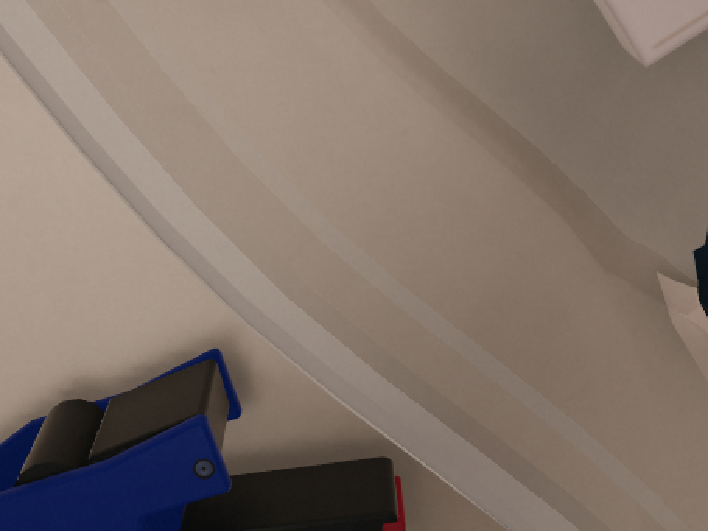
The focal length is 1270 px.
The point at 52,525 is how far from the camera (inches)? 11.0 inches.
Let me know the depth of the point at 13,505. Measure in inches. 10.9 inches.
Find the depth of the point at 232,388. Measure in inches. 12.1 inches.
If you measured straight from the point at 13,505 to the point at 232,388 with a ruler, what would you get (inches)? 2.3 inches.
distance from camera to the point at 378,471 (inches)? 11.9 inches.
